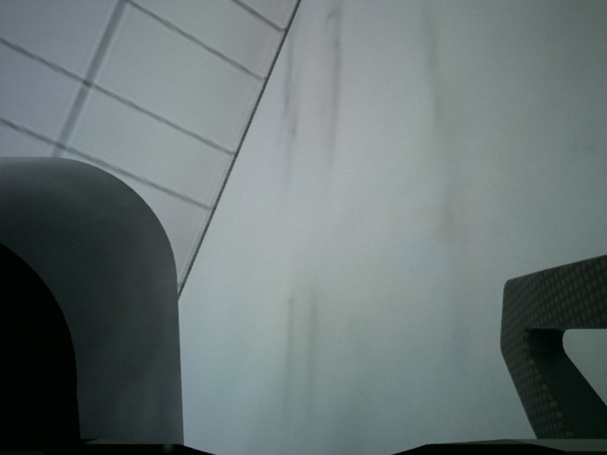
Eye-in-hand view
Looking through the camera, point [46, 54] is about 18 in away.
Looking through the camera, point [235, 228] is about 19 in away.
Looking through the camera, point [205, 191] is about 22 in away.
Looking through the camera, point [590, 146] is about 10 in away.
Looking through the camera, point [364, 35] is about 17 in away.
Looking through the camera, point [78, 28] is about 19 in away.
